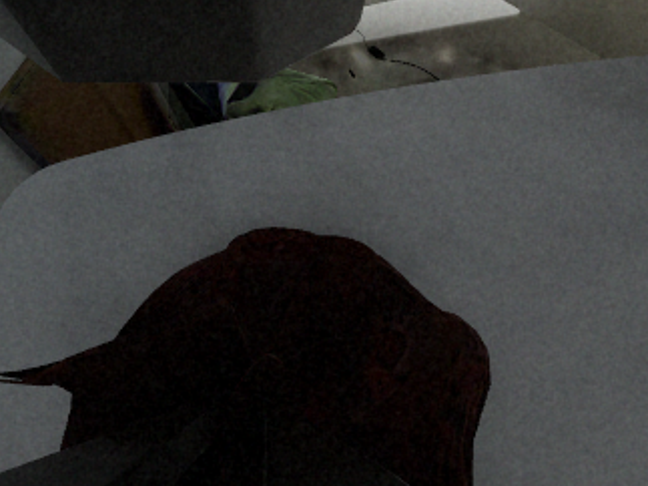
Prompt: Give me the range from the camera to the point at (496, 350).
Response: Around 6.2 in.

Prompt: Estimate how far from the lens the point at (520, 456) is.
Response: Around 5.4 in.

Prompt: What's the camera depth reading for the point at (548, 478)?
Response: Around 5.3 in.

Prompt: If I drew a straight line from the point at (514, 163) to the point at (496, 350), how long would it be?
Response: Around 4.8 in.

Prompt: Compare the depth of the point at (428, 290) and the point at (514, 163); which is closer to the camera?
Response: The point at (428, 290).

